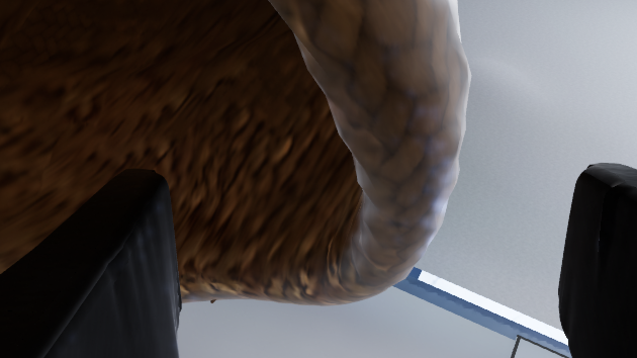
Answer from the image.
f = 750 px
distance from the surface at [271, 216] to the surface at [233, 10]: 2.5 inches
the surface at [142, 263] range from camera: 3.0 inches
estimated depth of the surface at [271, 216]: 6.3 inches
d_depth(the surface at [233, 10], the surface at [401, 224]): 4.2 inches
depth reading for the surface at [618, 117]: 71.3 inches
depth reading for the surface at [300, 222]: 5.9 inches
